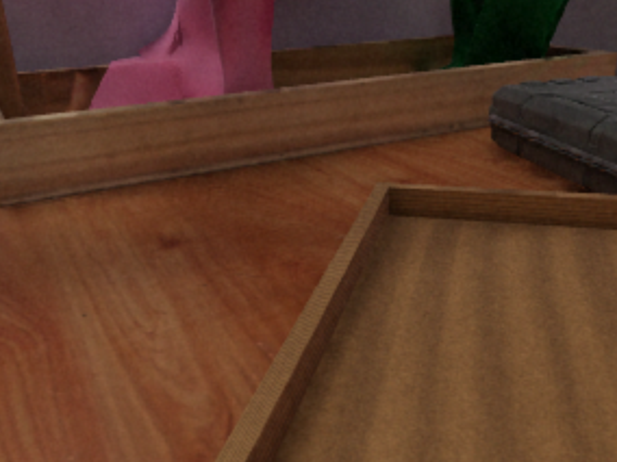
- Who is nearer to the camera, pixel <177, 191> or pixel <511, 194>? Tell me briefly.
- Closer: pixel <511, 194>
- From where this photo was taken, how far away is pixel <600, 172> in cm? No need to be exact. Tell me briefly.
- Roughly 42 centimeters from the viewpoint.
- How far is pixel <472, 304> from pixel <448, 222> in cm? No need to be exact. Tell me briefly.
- Roughly 10 centimeters in a straight line.
